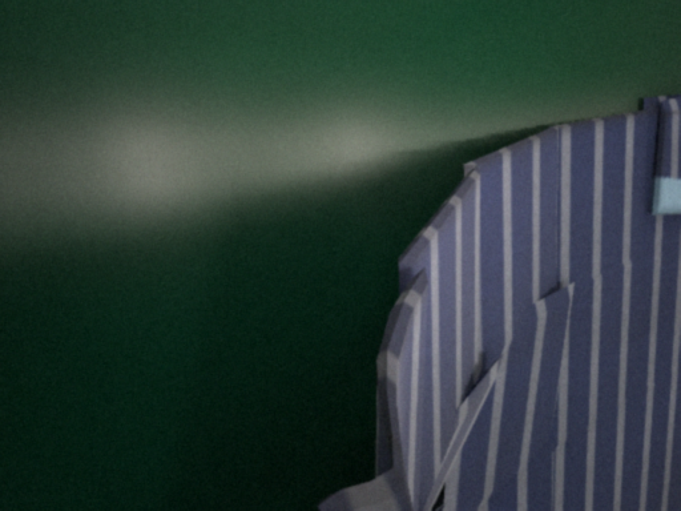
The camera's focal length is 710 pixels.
- Which is farther out, the spot at x=40, y=141 or the spot at x=363, y=121? Tell me briefly.
- The spot at x=363, y=121, I'd say.
- Which is farther out, the spot at x=539, y=109 or the spot at x=238, y=99? Tell me briefly.
- The spot at x=539, y=109, I'd say.
- Which is farther out, the spot at x=262, y=429 or the spot at x=635, y=52? Tell me briefly.
- The spot at x=635, y=52, I'd say.
- How far from the camera would you say the spot at x=379, y=241 is? Use m. Tell me briefly.
- I'd estimate 0.245 m.
- How far is the spot at x=539, y=109 away from the spot at x=262, y=429? Use m. Tell me briefly.
- The distance is about 0.168 m.
